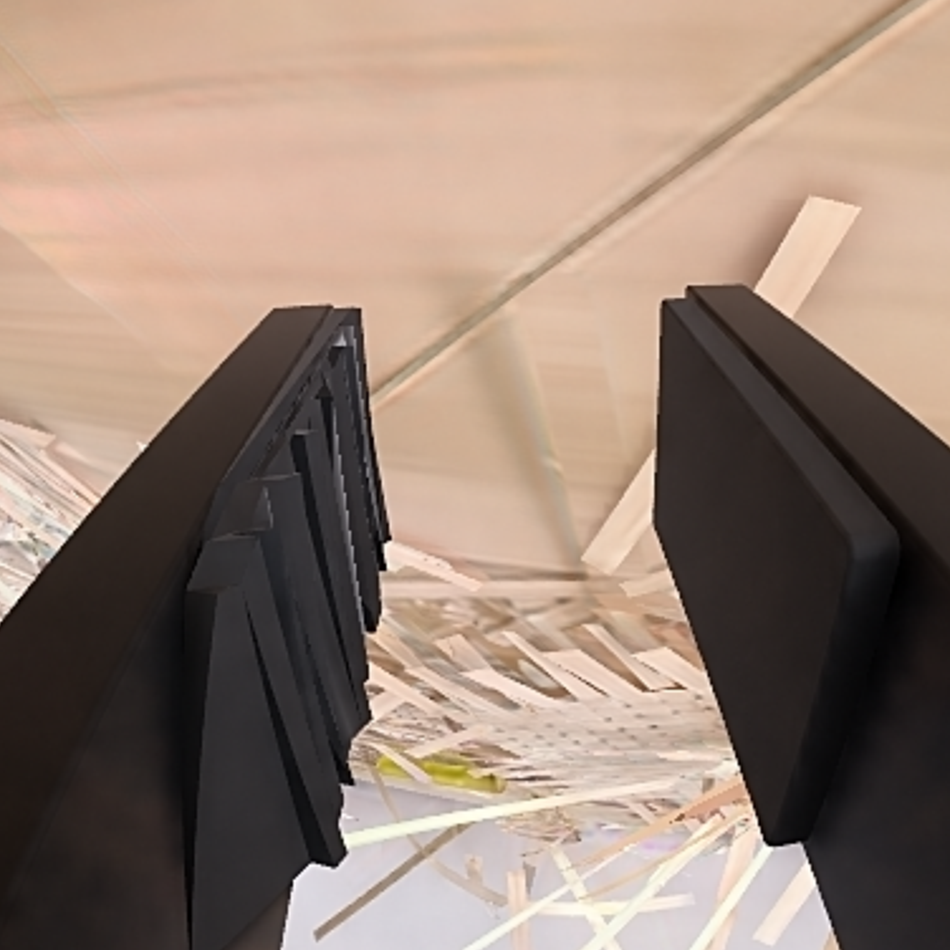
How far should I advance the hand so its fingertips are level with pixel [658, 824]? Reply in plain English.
Pixel [658, 824] lies ahead of the gripper tips, along the gripper axis, by 66 mm.

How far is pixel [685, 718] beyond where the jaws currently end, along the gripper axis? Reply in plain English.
Along where the gripper points, the separation between its tips and pixel [685, 718] is 120 mm.

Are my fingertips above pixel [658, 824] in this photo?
Yes.

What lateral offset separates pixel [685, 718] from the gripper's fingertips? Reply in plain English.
The lateral offset of pixel [685, 718] from the gripper fingertips is 70 mm right.

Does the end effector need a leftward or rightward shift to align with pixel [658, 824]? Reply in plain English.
From the hand's current position, pixel [658, 824] is to the right.

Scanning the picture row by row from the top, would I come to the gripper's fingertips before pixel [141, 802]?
Yes.

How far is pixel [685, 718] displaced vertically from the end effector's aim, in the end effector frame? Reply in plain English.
Seen from the wrist camera, pixel [685, 718] sits off the gripper axis vertically, at 178 mm down.

